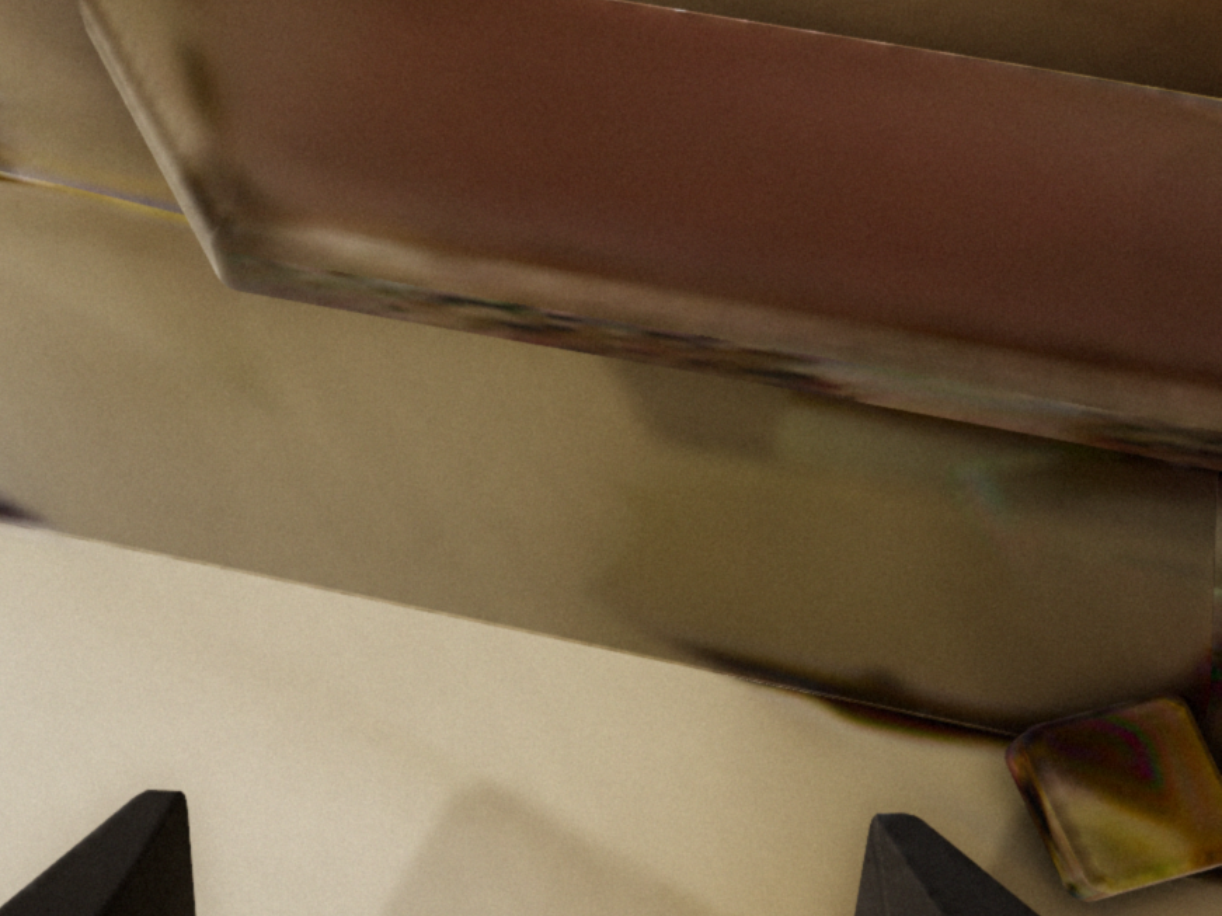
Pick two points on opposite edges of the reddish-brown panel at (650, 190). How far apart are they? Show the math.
Real size: about 2.3 cm
Endpoints: (622, 358), (682, 9)
Apparent size = sqrt((682 - 622)^2 + (358 - 9)^2) = 354 px
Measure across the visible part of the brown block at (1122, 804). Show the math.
Real size: about 1.5 cm
Endpoints: (1097, 708), (1145, 886)
Apparent size = sqrt((1145 - 1097)^2 + (886 - 708)^2) = 184 px
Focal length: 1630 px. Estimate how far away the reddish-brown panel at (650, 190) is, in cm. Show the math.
Depth = focal length * real size / apparent size = 1630 * 2.3 / 354 = 10.6 cm
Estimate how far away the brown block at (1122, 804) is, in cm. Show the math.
Depth = focal length * real size / apparent size = 1630 * 1.5 / 184 = 13.3 cm
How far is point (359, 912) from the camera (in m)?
0.14
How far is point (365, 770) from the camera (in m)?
0.15
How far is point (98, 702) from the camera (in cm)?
14.8
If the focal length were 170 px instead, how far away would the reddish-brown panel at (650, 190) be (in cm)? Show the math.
Depth = focal length * real size / apparent size = 170 * 2.3 / 354 = 1.1 cm
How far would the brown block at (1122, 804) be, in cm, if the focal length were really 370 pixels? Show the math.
Depth = focal length * real size / apparent size = 370 * 1.5 / 184 = 3.0 cm
